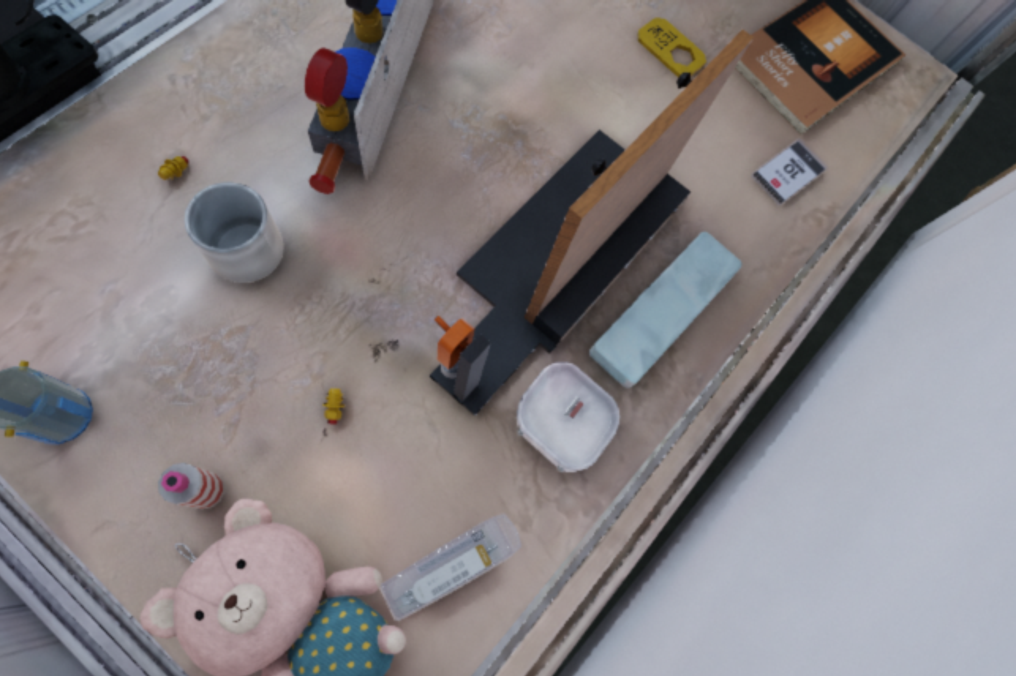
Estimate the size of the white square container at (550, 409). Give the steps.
Real span ≈ 9.1 cm
Opposite edges: (531, 384), (603, 451)
Span in pixels = sqrt((603 - 531)^2 + (451 - 384)^2) = 98 px
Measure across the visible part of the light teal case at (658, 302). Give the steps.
Real span ≈ 5.7 cm
Opposite edges: (644, 289), (685, 327)
Span in pixels = sqrt((685 - 644)^2 + (327 - 289)^2) = 56 px
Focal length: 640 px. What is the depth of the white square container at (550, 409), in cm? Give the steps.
Distance from the camera = focal length * real span / span in pixels = 640 * 9.1 / 98 = 59.4 cm
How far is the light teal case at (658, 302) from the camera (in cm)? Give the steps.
Distance from the camera = focal length * real span / span in pixels = 640 * 5.7 / 56 = 65.1 cm
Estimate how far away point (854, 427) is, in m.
0.526
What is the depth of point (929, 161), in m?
0.825
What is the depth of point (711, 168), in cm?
76.4
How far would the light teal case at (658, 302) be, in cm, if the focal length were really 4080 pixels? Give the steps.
Distance from the camera = focal length * real span / span in pixels = 4080 * 5.7 / 56 = 415.3 cm
